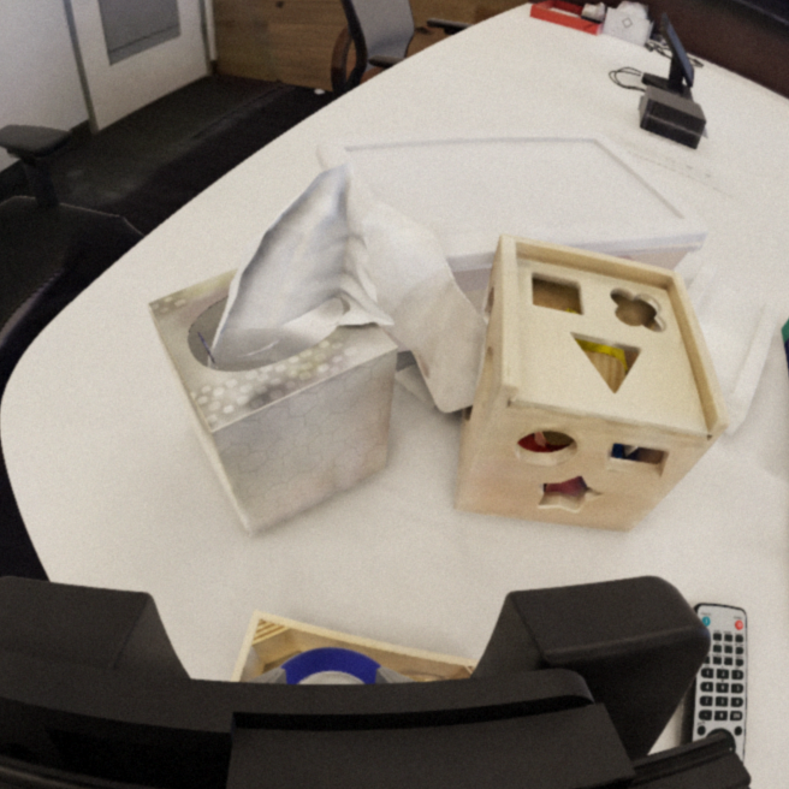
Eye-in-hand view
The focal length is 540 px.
> What distance along the pointing axis separates the jaws from the tissue box at pixel (328, 413) in inches? Digits only.
6.9
> What distance along the pointing axis separates the jaws from the tissue at pixel (280, 254) in inches? Digits only.
7.0
> What distance along the pointing axis separates the jaws from the wooden shape sorter cube at pixel (598, 286) in inches? Digits only.
9.1
> Please tell me how far I should go up or down in the tool frame to center on the tissue at pixel (280, 254). (in inches) Digits only. Count down as positive.
-4.0
> Lining up with the tissue box at pixel (328, 413) — what's the left/right and up/down move for the gripper in inches? Digits only. Positive means right and down.
(0.0, -0.6)
> Determine, in the wrist camera frame, whether the TCP must shift up or down to point straight at the wooden shape sorter cube at pixel (598, 286).
up
